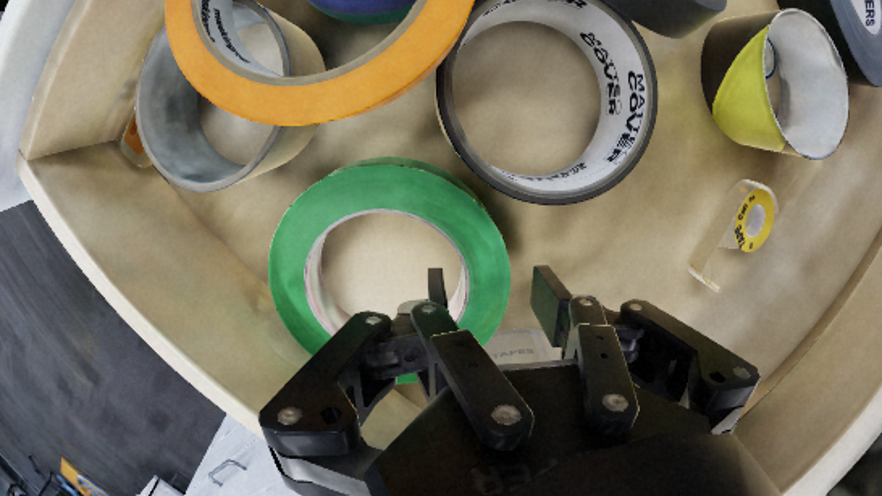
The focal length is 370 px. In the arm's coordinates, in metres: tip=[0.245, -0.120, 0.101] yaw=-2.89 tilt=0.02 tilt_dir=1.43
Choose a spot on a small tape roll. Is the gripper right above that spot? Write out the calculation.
Small tape roll: at (750, 199)
Where the gripper would land: (482, 264)
Offset right in the picture ≈ 0.169 m
Offset up in the picture ≈ 0.044 m
Picture right, in the arm's axes = (cos(yaw), sin(yaw)) = (cos(-2.89), sin(-2.89)) = (-0.969, -0.249)
Picture up, in the arm's axes = (-sin(yaw), cos(yaw)) = (0.249, -0.969)
Move = offset right × picture right + offset up × picture up = 0.169 × (-0.969, -0.249) + 0.044 × (0.249, -0.969) = (-0.153, -0.085) m
Target = tip + move = (0.245, -0.120) + (-0.153, -0.085) = (0.092, -0.205) m
Length of the move = √((-0.153)² + (-0.085)²) = 0.175 m
Lined up (within 0.02 m)? 0.175 ≥ 0.02, so no
